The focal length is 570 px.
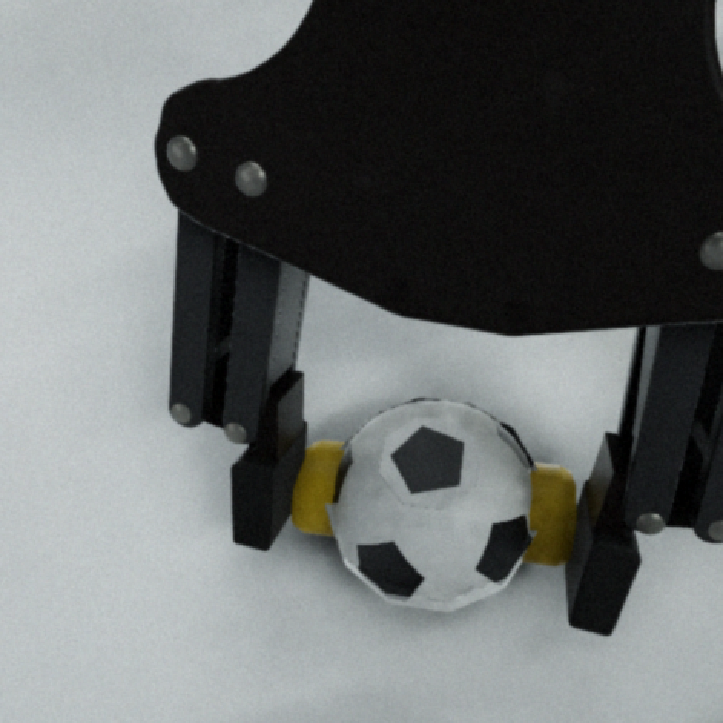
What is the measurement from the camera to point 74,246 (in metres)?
0.17

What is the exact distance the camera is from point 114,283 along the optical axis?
0.546 ft

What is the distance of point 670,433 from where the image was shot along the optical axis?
0.263 feet

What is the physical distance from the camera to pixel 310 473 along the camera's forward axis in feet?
0.38

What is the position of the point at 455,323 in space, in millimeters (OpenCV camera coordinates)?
(13, -5, 78)

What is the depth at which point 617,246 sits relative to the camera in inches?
2.67

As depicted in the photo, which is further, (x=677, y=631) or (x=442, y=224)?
(x=677, y=631)

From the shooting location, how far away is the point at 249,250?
0.09m

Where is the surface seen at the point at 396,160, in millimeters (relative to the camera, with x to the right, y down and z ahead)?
(5, -25, 71)

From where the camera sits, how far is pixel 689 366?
7.6 centimetres

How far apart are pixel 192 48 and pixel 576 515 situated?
198 mm

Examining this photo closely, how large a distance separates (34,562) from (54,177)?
0.12 metres

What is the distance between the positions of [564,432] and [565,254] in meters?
0.08

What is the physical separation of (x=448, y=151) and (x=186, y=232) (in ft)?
0.14

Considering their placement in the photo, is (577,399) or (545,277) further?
(577,399)

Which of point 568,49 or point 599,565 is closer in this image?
point 568,49

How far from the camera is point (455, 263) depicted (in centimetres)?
7.4
